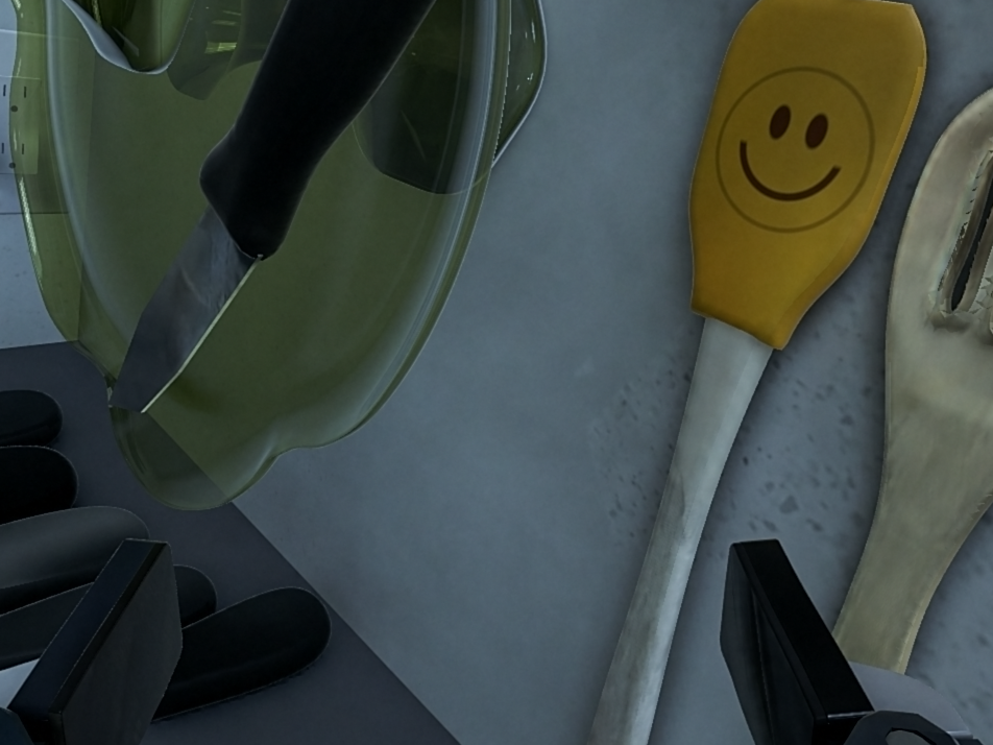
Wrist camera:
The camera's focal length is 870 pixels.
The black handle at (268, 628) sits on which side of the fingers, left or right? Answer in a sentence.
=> To reach the black handle at (268, 628), the hand has to go left.
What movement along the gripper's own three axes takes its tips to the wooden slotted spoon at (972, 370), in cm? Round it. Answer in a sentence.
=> The arm brings its fingertips to the wooden slotted spoon at (972, 370) by translating the gripper 13 cm right, 0 cm up and 7 cm forward.
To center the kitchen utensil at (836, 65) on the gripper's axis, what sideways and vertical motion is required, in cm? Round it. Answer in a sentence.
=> The end effector points straight at the kitchen utensil at (836, 65) after shifting 10 cm right and 8 cm up.
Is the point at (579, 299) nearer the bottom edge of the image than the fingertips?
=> No.
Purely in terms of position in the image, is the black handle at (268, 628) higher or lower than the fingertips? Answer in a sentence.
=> The black handle at (268, 628) is lower in the image.
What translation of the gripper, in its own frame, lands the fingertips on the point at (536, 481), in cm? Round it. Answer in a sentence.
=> The TCP reaches the point at (536, 481) after a tool-frame translation of 3 cm right, 8 cm down and 16 cm forward.
